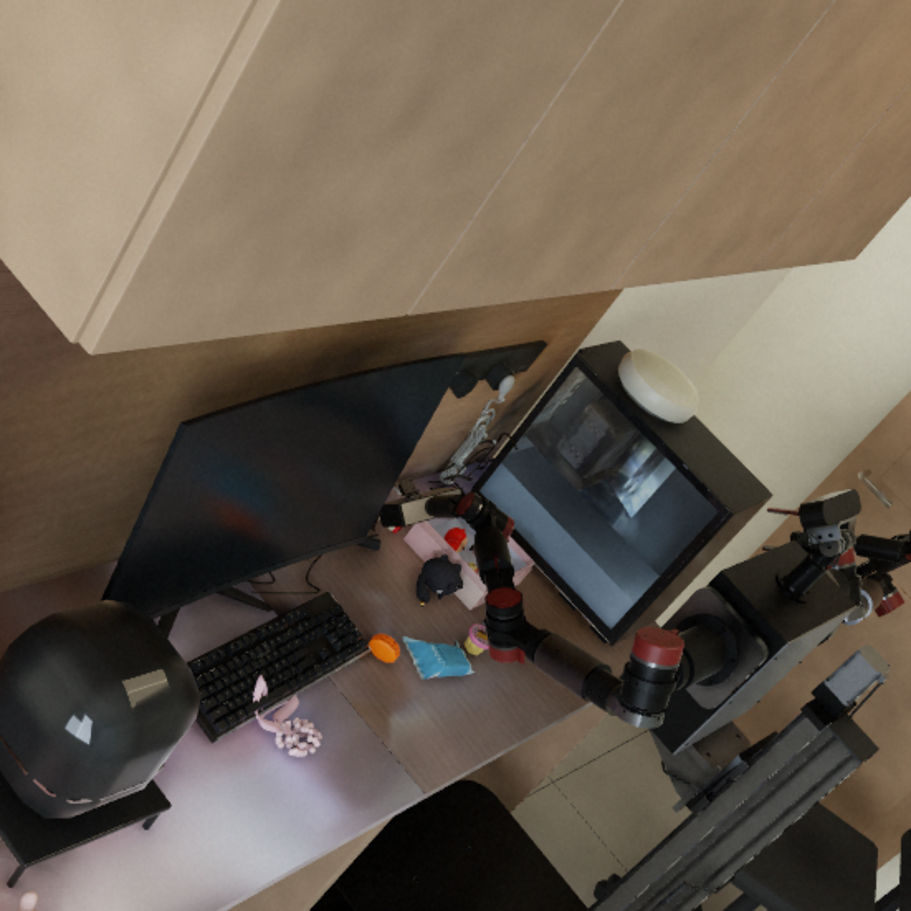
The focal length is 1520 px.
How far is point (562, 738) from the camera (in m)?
3.526
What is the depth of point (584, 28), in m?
1.478
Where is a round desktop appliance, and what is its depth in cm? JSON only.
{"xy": [100, 723], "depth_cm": 186.6}
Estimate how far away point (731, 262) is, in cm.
235.9
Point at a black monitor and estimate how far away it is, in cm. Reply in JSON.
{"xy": [341, 462], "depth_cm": 248.3}
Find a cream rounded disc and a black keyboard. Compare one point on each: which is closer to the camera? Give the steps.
Cream rounded disc: pixel (645, 387), depth ~ 297.0 cm
Black keyboard: pixel (306, 632), depth ~ 261.8 cm
Comparison: 261.8 < 297.0
Answer: black keyboard
